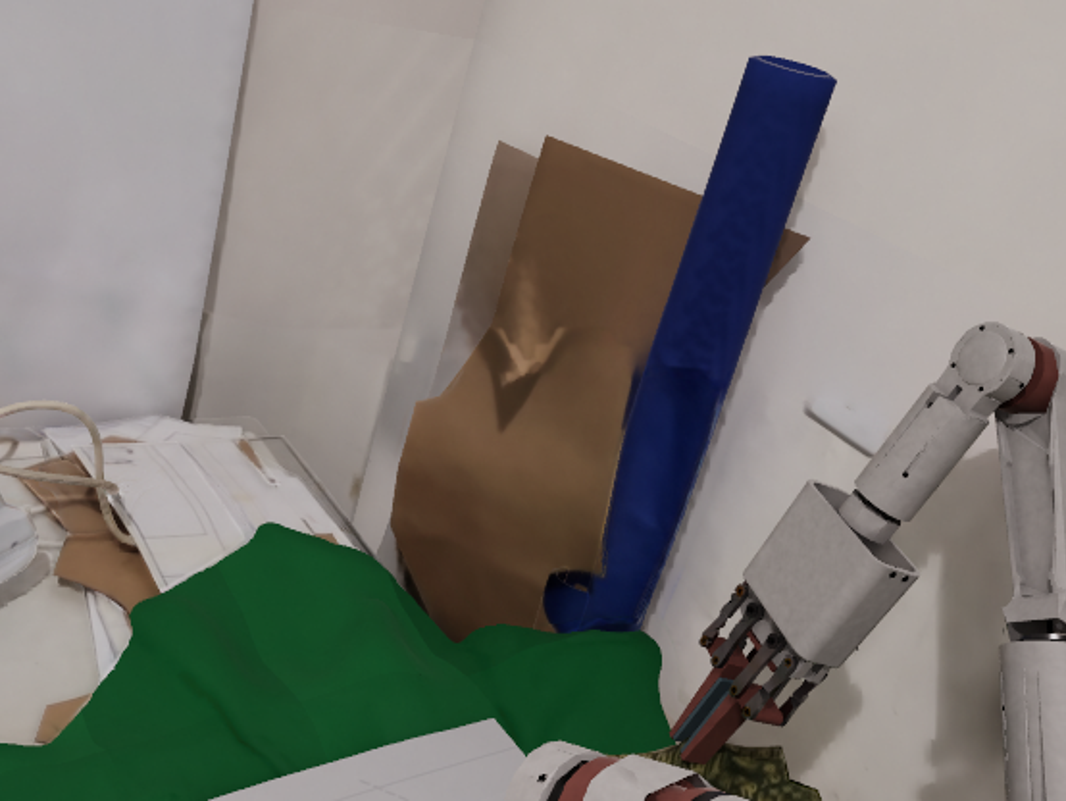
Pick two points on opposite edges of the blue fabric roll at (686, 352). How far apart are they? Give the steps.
Actual span ≈ 7.1 cm
Opposite edges: (654, 340), (734, 371)
Span in pixels = √((734 − 654)² + (371 − 340)²) = 86 px
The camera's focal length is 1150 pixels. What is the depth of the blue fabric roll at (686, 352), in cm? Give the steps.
Distance from the camera = focal length × actual span ÷ span in pixels = 1150 × 7.1 ÷ 86 = 94.9 cm
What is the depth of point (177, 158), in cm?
122.4
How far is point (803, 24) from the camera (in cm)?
97.7
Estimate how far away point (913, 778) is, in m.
0.898
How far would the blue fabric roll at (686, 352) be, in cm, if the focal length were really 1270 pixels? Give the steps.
Distance from the camera = focal length × actual span ÷ span in pixels = 1270 × 7.1 ÷ 86 = 104.8 cm
